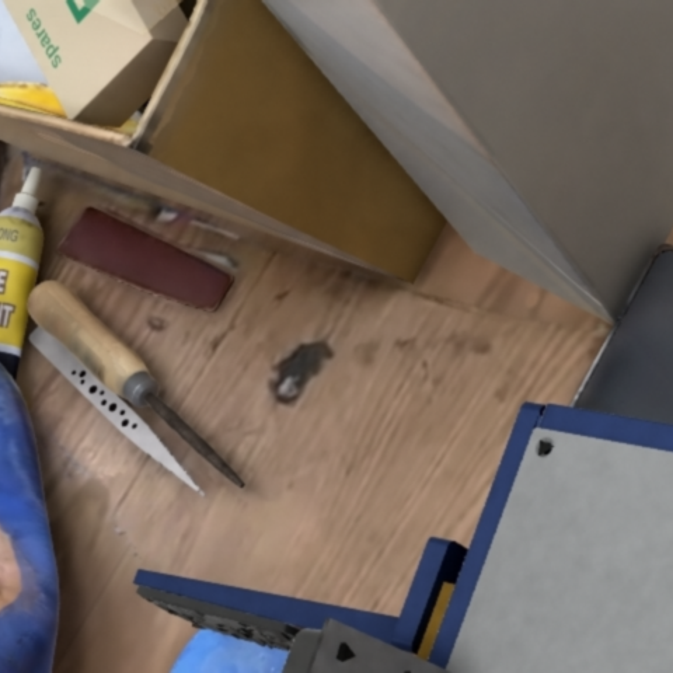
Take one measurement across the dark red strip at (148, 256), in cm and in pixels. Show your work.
Real size ~ 2.7 cm
Edge pixels: (134, 288), (158, 238)
Size in the image = sqrt((158 - 134)**2 + (288 - 238)**2) = 55 px
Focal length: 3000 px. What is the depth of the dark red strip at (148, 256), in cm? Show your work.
Distance = focal length * real size / size in the image = 3000 * 2.7 / 55 = 147.3 cm
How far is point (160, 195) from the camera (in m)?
1.398
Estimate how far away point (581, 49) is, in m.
1.180
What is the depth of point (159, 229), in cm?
140.7
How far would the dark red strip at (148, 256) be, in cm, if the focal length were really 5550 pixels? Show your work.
Distance = focal length * real size / size in the image = 5550 * 2.7 / 55 = 272.5 cm
